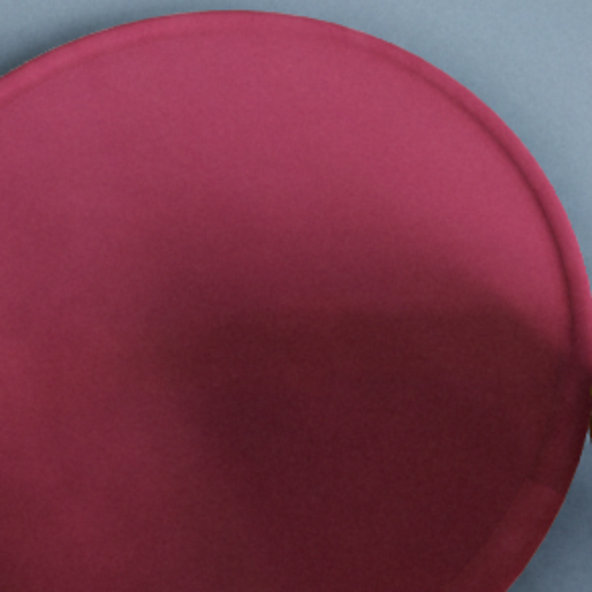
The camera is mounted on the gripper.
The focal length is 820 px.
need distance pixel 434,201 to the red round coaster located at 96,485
~2.0 inches
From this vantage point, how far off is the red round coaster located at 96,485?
~3.5 inches
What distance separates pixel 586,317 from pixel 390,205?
~1.1 inches
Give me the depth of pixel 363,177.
~4.1 inches
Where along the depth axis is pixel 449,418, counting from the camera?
~3.6 inches
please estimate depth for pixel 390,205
~4.0 inches
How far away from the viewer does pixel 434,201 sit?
~4.0 inches
